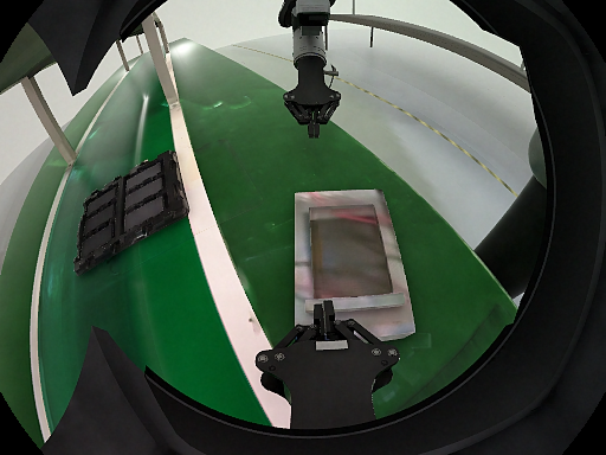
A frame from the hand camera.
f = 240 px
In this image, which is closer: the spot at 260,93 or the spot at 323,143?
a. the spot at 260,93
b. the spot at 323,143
b. the spot at 323,143
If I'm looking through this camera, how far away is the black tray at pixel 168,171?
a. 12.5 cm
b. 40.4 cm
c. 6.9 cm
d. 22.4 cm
b. 40.4 cm
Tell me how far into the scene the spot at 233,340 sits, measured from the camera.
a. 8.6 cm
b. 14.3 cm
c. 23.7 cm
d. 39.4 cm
c. 23.7 cm
